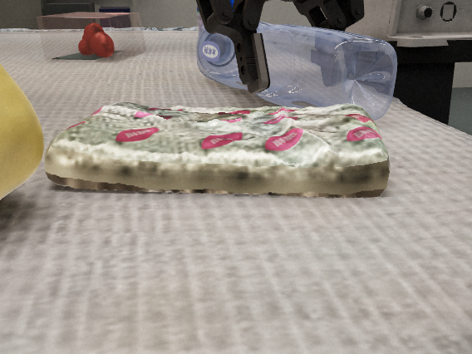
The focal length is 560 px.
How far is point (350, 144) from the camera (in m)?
0.24
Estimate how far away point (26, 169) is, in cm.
21.5
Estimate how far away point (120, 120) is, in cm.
27.2
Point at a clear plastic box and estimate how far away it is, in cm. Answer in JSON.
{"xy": [71, 29], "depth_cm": 63.9}
